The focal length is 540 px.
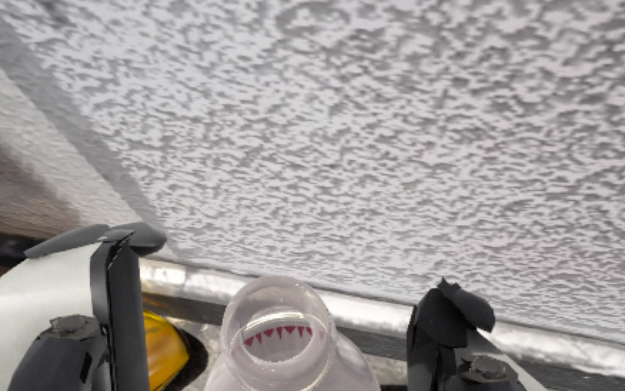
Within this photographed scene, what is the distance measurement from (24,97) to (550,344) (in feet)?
1.199

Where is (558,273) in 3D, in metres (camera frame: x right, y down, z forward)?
(0.136, 0.044, 0.308)

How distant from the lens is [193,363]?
43.5 cm

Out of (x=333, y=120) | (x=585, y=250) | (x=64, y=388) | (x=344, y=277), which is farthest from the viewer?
(x=344, y=277)

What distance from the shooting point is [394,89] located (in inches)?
8.11

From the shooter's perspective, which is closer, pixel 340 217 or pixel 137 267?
pixel 137 267

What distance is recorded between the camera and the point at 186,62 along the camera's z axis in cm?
21.2

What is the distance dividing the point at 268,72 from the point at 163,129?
7.3 centimetres

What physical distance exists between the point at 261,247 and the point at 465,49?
20.6 centimetres

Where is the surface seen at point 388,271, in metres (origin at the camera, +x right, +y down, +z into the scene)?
(0.049, 0.049, 0.348)

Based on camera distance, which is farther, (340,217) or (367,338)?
(367,338)

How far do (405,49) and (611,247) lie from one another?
0.163 meters

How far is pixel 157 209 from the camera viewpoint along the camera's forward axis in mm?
331

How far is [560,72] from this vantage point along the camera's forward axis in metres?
0.187

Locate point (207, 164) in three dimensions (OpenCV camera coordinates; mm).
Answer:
(-55, -16, 275)

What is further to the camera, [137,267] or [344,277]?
[344,277]

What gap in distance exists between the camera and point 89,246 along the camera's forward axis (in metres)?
0.096

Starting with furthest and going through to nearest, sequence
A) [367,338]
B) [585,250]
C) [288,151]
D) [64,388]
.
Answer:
[367,338] > [585,250] > [288,151] > [64,388]

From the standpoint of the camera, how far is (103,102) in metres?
0.244

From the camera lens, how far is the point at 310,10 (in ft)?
0.594

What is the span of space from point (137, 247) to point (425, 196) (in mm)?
186

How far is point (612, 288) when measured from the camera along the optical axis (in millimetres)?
313

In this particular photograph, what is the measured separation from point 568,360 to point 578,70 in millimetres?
264
